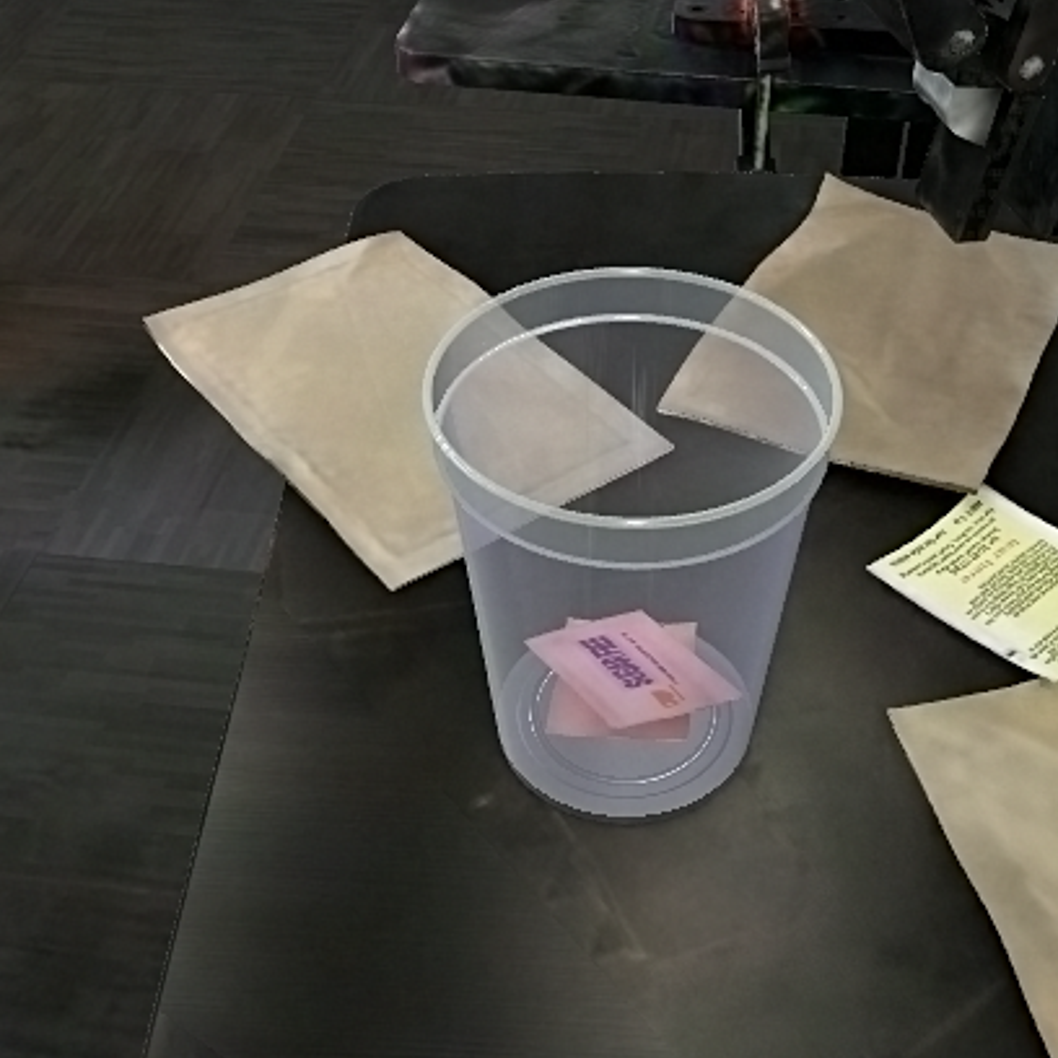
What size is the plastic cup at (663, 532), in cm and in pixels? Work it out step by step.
Actual span ≈ 13.1 cm
Opposite edges: (602, 270), (723, 787)
Apparent span = √((723 − 602)² + (787 − 270)²) = 531 px
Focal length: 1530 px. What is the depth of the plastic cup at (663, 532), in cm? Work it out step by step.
Distance from the camera = focal length × actual span ÷ apparent span = 1530 × 13.1 ÷ 531 = 37.7 cm
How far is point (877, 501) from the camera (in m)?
0.473
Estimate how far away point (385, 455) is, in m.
0.484
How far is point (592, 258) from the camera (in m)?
0.582
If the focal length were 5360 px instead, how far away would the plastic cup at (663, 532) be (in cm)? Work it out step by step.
Distance from the camera = focal length × actual span ÷ apparent span = 5360 × 13.1 ÷ 531 = 132.2 cm
